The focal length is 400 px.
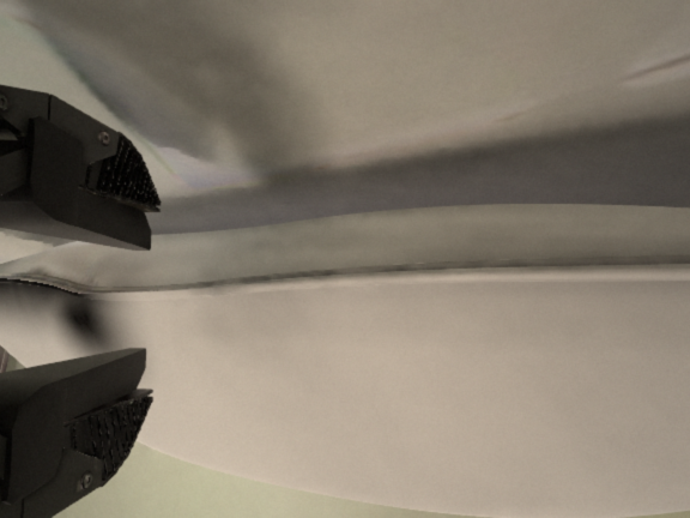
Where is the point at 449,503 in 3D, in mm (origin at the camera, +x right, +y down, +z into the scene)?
(49, 115, 193)

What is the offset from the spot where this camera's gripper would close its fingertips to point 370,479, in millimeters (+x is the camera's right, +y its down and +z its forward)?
(107, 95, 24)

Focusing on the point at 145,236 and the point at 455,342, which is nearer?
the point at 455,342

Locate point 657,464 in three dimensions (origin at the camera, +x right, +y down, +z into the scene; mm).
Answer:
(106, 70, 144)

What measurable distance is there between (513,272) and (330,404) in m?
0.109

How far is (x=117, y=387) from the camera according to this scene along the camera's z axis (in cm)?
14.8

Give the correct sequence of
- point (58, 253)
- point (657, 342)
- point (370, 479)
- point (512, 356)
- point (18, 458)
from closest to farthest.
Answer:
1. point (18, 458)
2. point (657, 342)
3. point (512, 356)
4. point (370, 479)
5. point (58, 253)

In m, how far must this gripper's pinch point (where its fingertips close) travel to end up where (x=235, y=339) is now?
0.047

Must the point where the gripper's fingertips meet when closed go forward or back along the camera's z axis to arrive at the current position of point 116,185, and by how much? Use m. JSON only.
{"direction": "back", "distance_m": 0.045}

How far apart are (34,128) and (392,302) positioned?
4.93 inches

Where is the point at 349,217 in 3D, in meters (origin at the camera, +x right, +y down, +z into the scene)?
(0.002, -0.022, 0.212)

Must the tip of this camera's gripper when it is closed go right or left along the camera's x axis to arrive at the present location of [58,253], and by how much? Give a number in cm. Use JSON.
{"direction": "left", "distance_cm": 11.6}

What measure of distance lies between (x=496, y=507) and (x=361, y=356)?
0.092 meters

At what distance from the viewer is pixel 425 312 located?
0.153 meters

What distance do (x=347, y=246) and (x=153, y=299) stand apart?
0.370 feet

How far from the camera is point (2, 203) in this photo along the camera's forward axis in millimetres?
101

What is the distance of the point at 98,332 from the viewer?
24.9cm

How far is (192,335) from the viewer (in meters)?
0.212

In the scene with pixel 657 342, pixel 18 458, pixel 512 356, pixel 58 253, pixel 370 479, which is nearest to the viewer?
pixel 18 458

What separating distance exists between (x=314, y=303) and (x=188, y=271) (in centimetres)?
8.2

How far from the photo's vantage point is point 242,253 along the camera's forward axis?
0.670ft

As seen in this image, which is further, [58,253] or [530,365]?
[58,253]

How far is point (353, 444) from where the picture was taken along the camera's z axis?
0.201 meters

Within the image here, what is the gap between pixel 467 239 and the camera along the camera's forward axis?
0.155 meters

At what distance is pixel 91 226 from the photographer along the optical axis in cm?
12.7

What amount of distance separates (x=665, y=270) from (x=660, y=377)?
3.6 cm
